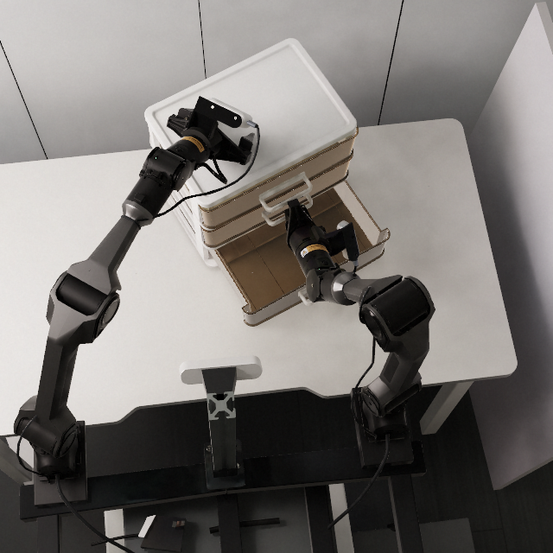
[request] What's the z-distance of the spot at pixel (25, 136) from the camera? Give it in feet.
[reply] 7.3 feet
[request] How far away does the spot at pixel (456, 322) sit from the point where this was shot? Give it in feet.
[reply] 6.4 feet
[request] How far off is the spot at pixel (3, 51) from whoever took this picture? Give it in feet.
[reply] 6.3 feet
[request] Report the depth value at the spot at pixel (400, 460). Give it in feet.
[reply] 5.9 feet
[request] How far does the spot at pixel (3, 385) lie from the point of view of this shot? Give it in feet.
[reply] 6.2 feet
